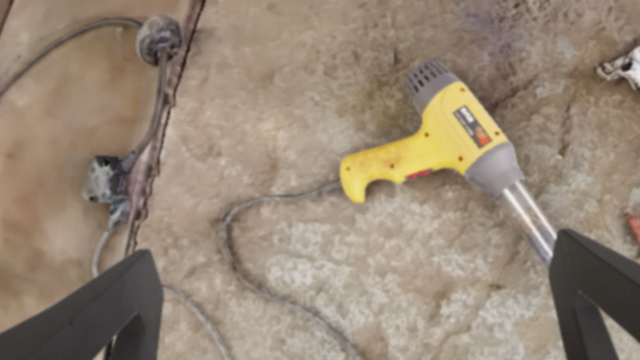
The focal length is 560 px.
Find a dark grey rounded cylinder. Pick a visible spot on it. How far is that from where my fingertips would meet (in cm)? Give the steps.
Where the fingertips would meet: pixel (356, 264), depth ≈ 12.0 cm
Dark grey rounded cylinder: pixel (169, 28), depth ≈ 65.5 cm
Forward = object depth − fingertip depth = 65.5 − 12.0 = 53.5 cm
Right of the fingertips ≈ -21.3 cm
Down from the fingertips ≈ -19.6 cm
Distance = √(forward² + right² + down²) = √(53.5² + (-21.3)² + (-19.6)²) = 60.8 cm
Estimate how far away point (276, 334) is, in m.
0.594
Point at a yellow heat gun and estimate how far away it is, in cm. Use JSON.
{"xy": [496, 172], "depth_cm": 52.7}
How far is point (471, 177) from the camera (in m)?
0.542
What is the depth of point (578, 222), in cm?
54.3
